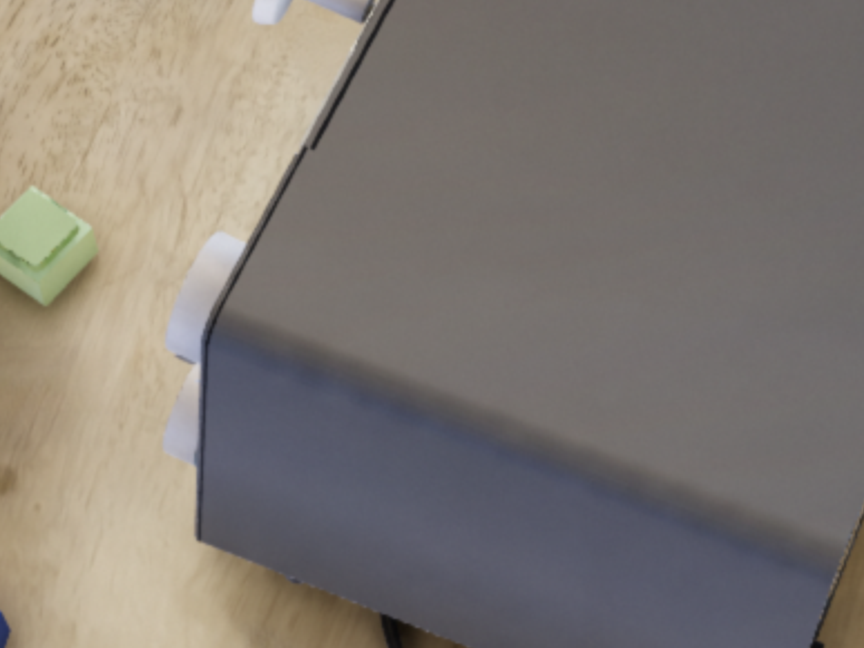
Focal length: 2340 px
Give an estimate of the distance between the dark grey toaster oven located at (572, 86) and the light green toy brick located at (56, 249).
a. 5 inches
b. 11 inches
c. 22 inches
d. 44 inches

b

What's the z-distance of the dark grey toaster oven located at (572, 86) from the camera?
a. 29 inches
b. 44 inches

a

